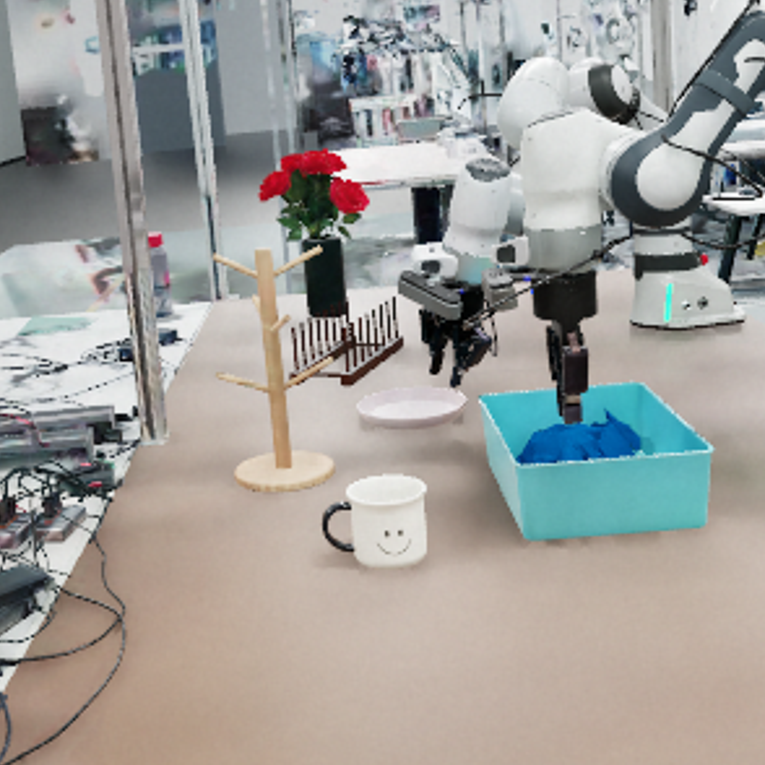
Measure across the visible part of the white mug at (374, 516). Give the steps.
Actual span ≈ 11.9 cm
Endpoints: (374, 476), (374, 569)
Apparent span = 569 − 476 = 93 px
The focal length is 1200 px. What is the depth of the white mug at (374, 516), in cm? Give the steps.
Distance = focal length × actual span ÷ apparent span = 1200 × 11.9 ÷ 93 = 153.5 cm
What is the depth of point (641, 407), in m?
1.738
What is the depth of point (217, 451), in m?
1.929
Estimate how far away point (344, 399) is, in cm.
215.9
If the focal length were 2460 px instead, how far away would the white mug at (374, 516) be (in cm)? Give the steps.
Distance = focal length × actual span ÷ apparent span = 2460 × 11.9 ÷ 93 = 314.8 cm
